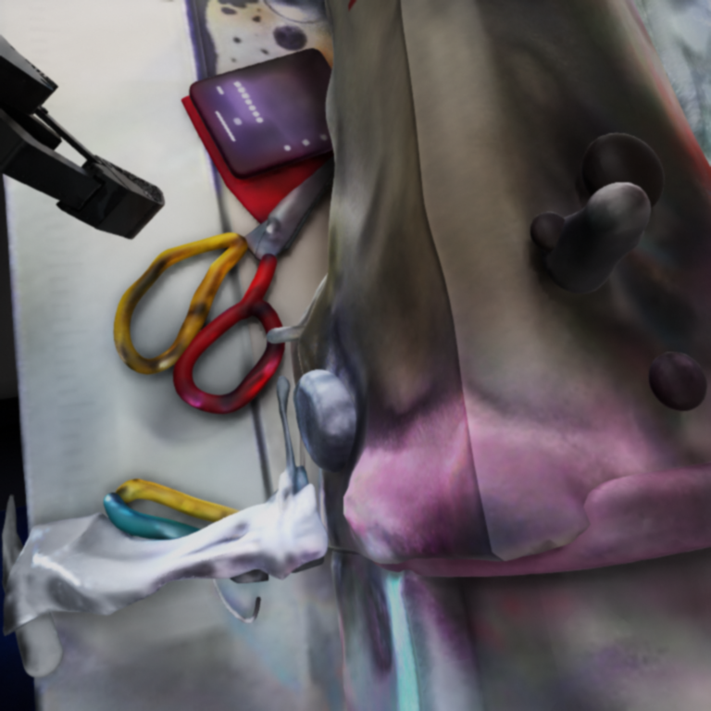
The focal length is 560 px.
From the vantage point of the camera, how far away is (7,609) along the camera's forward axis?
0.322 metres

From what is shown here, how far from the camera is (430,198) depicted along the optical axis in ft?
0.624

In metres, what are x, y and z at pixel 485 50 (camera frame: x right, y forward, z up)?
(0.047, 0.201, 0.109)

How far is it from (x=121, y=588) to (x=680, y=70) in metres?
0.750

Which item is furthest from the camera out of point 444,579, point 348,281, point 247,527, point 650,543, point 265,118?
point 265,118

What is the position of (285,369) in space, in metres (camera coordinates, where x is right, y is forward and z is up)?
(-0.051, 0.409, -0.010)

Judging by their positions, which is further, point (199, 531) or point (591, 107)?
point (199, 531)

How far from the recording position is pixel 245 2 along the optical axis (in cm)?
49.3

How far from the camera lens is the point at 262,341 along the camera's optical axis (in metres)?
0.411

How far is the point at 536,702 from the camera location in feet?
0.580

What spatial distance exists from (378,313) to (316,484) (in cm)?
13.5

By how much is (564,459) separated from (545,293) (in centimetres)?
5.3

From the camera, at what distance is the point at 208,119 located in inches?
17.18

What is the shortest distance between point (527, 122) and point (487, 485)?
126mm

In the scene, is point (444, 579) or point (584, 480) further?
point (444, 579)

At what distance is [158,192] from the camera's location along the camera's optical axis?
0.321m

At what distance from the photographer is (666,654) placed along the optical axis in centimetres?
16.8
